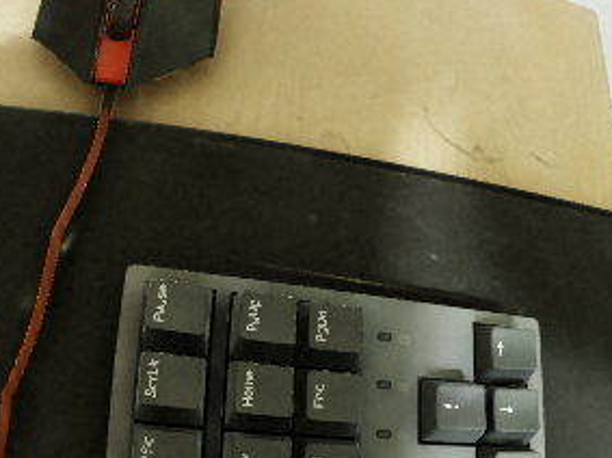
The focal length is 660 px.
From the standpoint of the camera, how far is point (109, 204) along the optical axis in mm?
211

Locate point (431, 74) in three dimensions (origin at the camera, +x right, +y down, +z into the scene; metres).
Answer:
(0.051, -0.065, 0.264)

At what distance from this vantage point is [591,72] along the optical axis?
28.8 centimetres

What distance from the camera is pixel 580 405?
8.46 inches

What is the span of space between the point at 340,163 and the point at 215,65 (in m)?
0.062

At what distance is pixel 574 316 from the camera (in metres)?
0.229

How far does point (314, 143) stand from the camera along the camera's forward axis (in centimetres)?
23.9

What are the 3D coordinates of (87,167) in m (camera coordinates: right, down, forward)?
(-0.072, -0.021, 0.209)

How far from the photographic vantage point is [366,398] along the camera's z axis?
18.0cm

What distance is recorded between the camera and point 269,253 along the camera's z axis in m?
0.215

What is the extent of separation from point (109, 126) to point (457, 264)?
0.132m

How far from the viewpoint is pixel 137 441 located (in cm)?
14.8

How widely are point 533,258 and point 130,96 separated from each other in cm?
16.0

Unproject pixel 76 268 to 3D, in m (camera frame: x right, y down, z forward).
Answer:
(-0.073, 0.011, 0.201)

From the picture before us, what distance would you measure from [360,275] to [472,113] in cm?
9.1

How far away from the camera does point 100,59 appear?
0.217m
